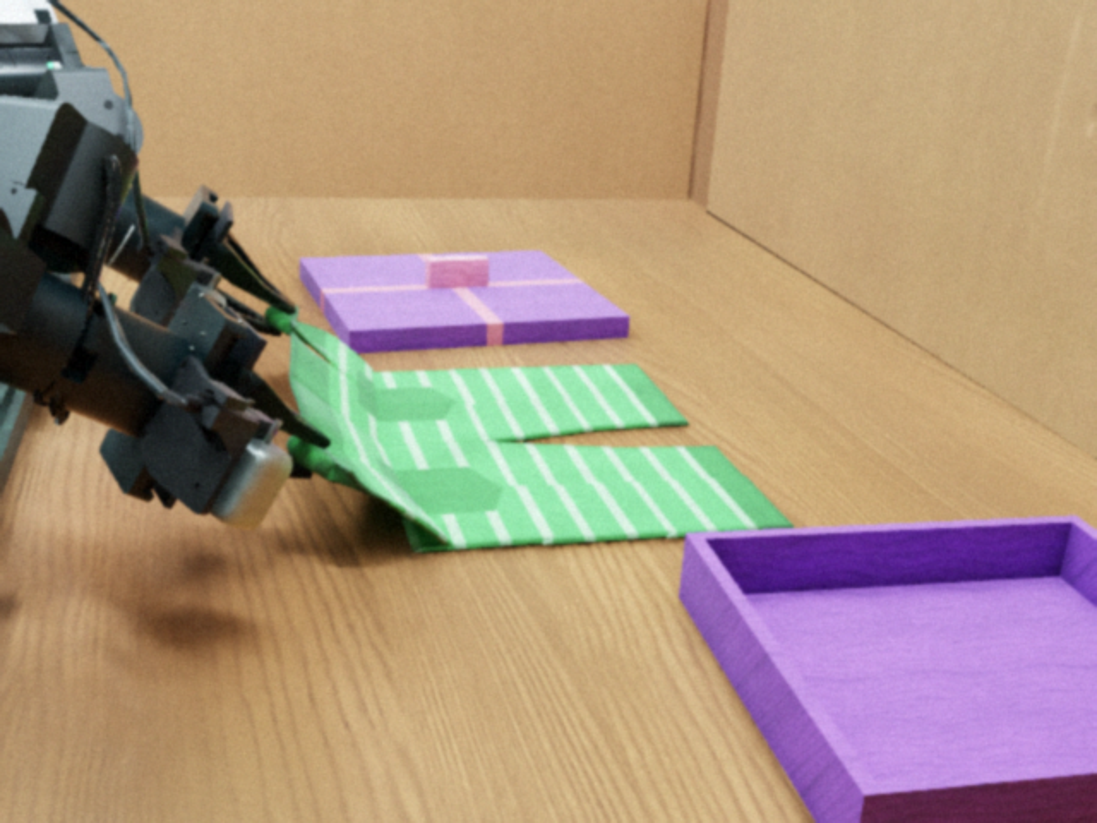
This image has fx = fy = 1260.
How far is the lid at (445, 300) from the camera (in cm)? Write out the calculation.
Real size ≈ 25.7 cm
Endpoints: (318, 305), (604, 296)
Size in pixels = sqrt((604 - 318)^2 + (305 - 296)^2) = 286 px
Distance from the camera = focal length * real size / size in pixels = 1260 * 25.7 / 286 = 113.2 cm
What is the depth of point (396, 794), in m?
0.519
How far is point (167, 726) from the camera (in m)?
0.553
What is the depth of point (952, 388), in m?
1.037
